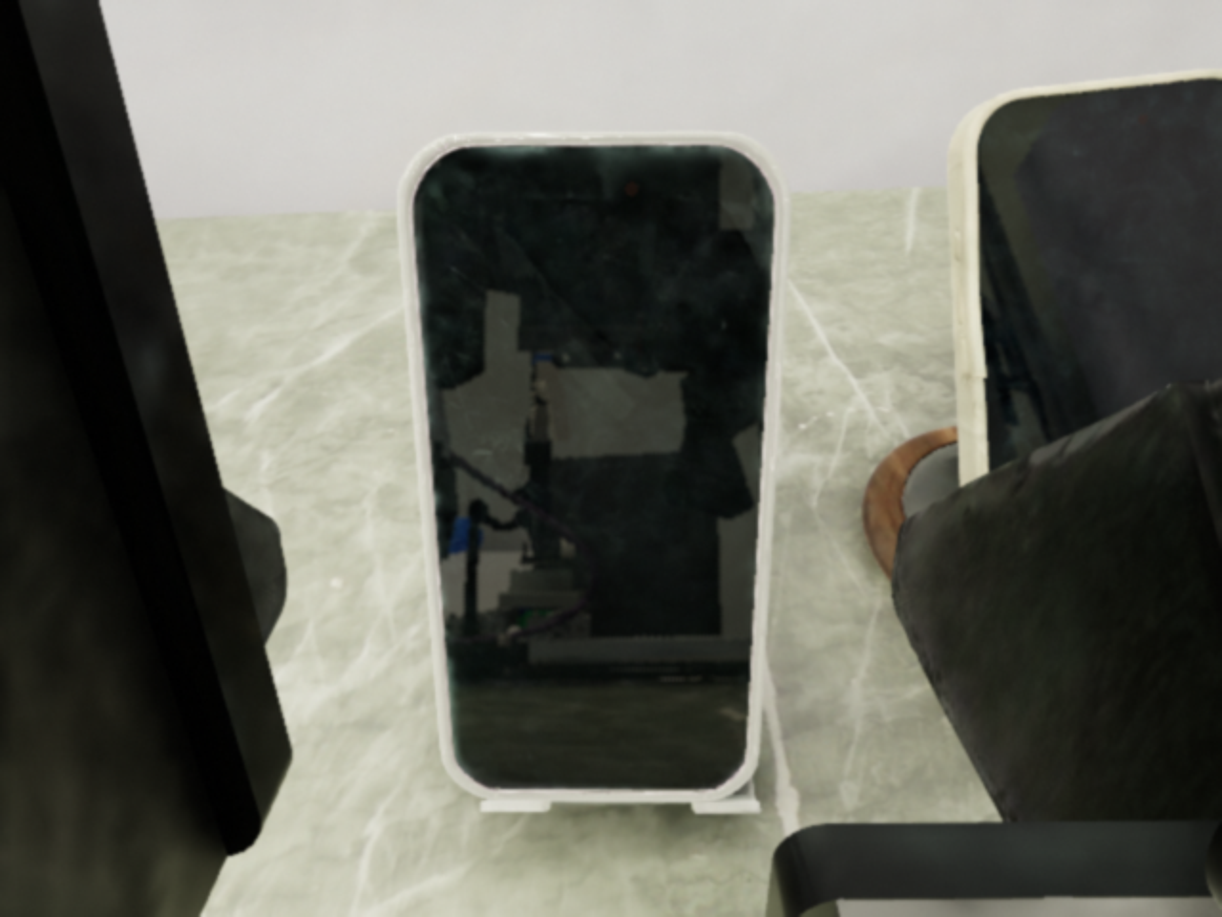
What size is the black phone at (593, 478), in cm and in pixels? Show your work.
True size ≈ 15.1 cm
Edge pixels: (593, 132), (593, 801)
Apparent size = 801 − 132 = 669 px
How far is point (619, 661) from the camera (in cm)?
19.8
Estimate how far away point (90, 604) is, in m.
0.022
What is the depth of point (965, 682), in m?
0.100
